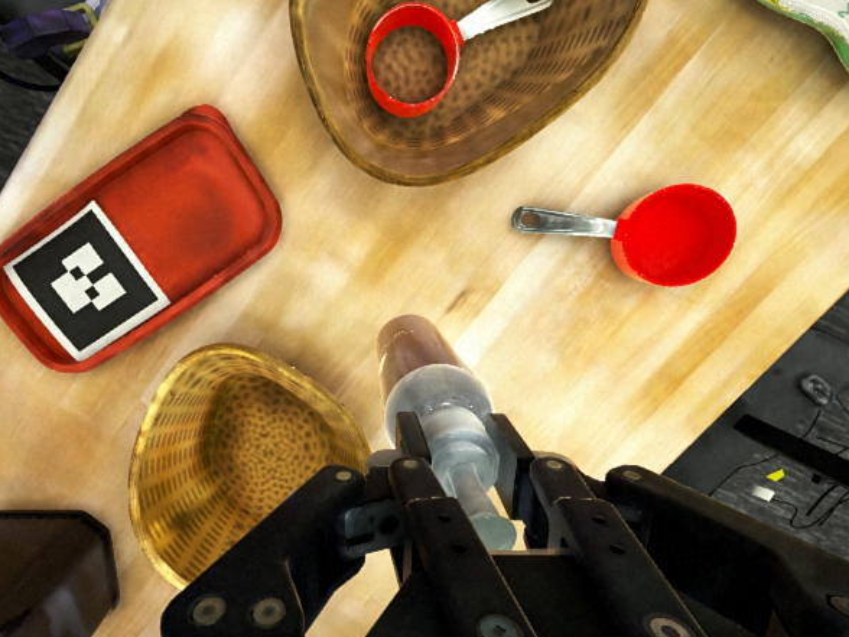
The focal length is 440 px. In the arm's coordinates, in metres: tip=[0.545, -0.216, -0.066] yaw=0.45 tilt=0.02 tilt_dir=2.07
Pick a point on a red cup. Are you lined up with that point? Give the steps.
Red cup: pixel (503, 7)
Where the gripper would land: (438, 412)
Gap right in the picture: about 0.061 m
Gap up in the picture: about 0.223 m
Picture right, in the arm's axes = (cos(yaw), sin(yaw)) = (cos(0.45), sin(0.45)) = (0.900, 0.435)
Picture up, in the arm's axes = (-sin(yaw), cos(yaw)) = (-0.435, 0.900)
Move = gap right * picture right + gap up * picture up = 0.061 * (0.900, 0.435) + 0.223 * (-0.435, 0.900) = (-0.042, 0.227) m
Goal = tip + move = (0.545, -0.216) + (-0.042, 0.227) = (0.503, 0.011) m
Distance to move = sqrt((-0.042)^2 + 0.227^2) = 0.231 m
Lined up (within 0.02 m)? 0.231 >= 0.02, so no
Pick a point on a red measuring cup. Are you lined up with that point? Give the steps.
Red measuring cup: pixel (698, 240)
Where the gripper would land: (438, 412)
Gap right in the picture: about 0.230 m
Gap up in the picture: about 0.073 m
Picture right, in the arm's axes = (cos(yaw), sin(yaw)) = (cos(0.45), sin(0.45)) = (0.900, 0.435)
Picture up, in the arm's axes = (-sin(yaw), cos(yaw)) = (-0.435, 0.900)
Move = gap right * picture right + gap up * picture up = 0.230 * (0.900, 0.435) + 0.073 * (-0.435, 0.900) = (0.175, 0.166) m
Goal = tip + move = (0.545, -0.216) + (0.175, 0.166) = (0.720, -0.050) m
Distance to move = sqrt(0.175^2 + 0.166^2) = 0.241 m
Lined up (within 0.02 m)? 0.241 >= 0.02, so no
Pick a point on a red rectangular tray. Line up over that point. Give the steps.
Red rectangular tray: pixel (198, 221)
Where the gripper would land: (438, 412)
Gap right in the picture: about -0.164 m
Gap up in the picture: about 0.088 m
Picture right, in the arm's axes = (cos(yaw), sin(yaw)) = (cos(0.45), sin(0.45)) = (0.900, 0.435)
Picture up, in the arm's axes = (-sin(yaw), cos(yaw)) = (-0.435, 0.900)
Move = gap right * picture right + gap up * picture up = -0.164 * (0.900, 0.435) + 0.088 * (-0.435, 0.900) = (-0.186, 0.008) m
Goal = tip + move = (0.545, -0.216) + (-0.186, 0.008) = (0.359, -0.208) m
Distance to move = sqrt((-0.186)^2 + 0.008^2) = 0.186 m
Already lined up (within 0.02 m)? 0.186 >= 0.02, so no
